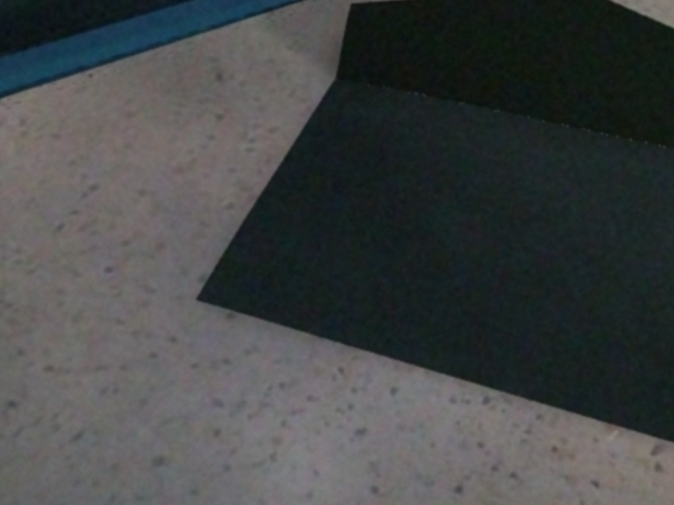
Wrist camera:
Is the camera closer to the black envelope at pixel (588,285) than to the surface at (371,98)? yep
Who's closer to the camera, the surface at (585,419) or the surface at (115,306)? Of the surface at (585,419) and the surface at (115,306), the camera is closer to the surface at (585,419).
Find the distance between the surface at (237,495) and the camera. The camera sees the surface at (237,495) at a depth of 16.5 centimeters.
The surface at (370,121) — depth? The camera is separated from the surface at (370,121) by 25.9 centimeters.
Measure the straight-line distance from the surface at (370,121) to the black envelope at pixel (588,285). The surface at (370,121) and the black envelope at pixel (588,285) are 10.7 centimeters apart.
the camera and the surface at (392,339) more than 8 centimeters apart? yep
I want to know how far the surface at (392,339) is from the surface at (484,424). distance from the surface at (392,339) to the surface at (484,424) is roughly 3.6 centimeters
